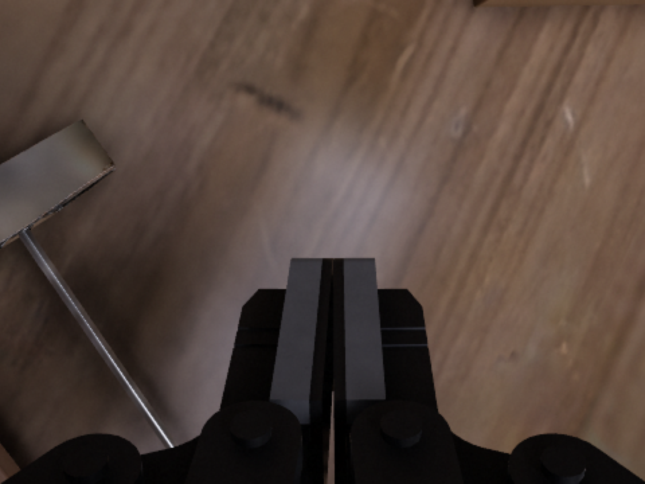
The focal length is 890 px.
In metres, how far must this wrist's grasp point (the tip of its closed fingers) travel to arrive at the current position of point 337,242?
0.097

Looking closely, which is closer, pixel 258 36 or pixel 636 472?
pixel 258 36

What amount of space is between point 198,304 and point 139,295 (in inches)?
0.59

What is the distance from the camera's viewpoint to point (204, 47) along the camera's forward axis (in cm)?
23.1

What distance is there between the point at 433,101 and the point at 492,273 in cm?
5.1

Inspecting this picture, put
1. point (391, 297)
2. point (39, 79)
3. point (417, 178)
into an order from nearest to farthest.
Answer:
point (391, 297) < point (39, 79) < point (417, 178)

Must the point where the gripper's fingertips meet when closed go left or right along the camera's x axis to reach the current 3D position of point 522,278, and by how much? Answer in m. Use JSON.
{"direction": "right", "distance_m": 0.055}

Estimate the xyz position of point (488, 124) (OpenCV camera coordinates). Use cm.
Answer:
(4.7, -3.3, 25.0)

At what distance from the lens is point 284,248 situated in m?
0.236

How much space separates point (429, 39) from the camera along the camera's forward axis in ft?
0.807

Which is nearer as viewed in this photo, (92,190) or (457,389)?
(92,190)

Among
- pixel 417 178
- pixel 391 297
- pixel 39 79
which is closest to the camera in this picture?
pixel 391 297

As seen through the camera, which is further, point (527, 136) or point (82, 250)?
point (527, 136)

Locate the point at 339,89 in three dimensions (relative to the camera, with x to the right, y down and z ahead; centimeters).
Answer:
(0.5, -4.1, 24.0)

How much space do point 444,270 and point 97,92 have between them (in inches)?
4.07

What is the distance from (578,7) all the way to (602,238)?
68mm

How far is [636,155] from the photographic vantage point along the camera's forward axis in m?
0.262

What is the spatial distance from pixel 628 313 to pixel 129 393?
5.72 inches

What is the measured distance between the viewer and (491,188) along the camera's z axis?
9.87 inches

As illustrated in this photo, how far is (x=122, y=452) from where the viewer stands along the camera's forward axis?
104 mm

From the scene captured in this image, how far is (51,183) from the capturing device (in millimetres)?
211

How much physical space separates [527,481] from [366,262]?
5.0 cm

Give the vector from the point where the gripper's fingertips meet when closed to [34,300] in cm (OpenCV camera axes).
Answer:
(-7.2, 0.0, 7.8)

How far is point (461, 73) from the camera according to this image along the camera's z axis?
0.248 m

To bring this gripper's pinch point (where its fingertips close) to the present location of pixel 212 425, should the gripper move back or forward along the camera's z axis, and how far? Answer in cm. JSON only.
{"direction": "back", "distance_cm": 3.6}

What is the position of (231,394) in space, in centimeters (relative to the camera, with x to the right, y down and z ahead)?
(-1.2, 2.0, 12.0)

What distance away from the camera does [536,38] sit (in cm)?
25.4
